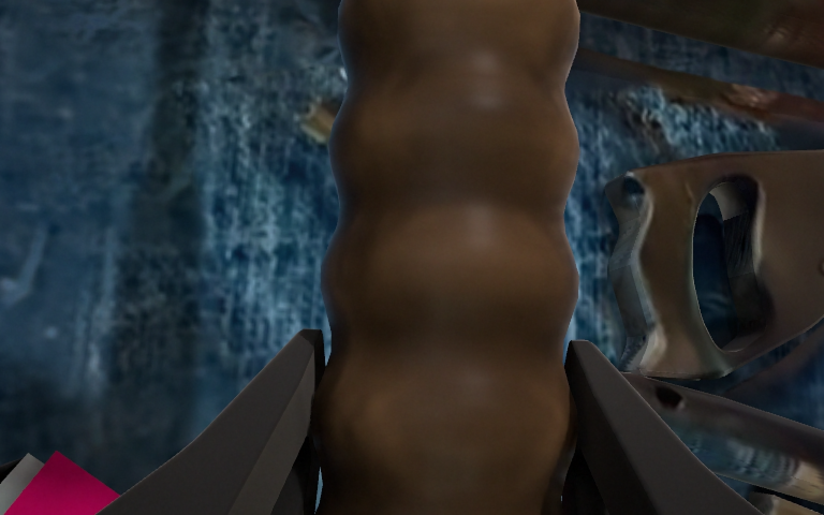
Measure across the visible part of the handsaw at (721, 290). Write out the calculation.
True size ≈ 9.9 cm
Endpoints: (713, 153), (726, 374)
Size in pixels = sqrt((726 - 713)^2 + (374 - 153)^2) = 221 px
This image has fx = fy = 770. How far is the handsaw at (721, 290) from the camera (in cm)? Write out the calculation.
Distance = focal length * true size / size in pixels = 770 * 9.9 / 221 = 34.5 cm
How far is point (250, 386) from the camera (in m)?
0.089
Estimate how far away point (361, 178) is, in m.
0.097
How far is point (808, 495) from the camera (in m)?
0.327
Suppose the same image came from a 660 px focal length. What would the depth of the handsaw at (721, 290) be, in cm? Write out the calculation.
Distance = focal length * true size / size in pixels = 660 * 9.9 / 221 = 29.6 cm
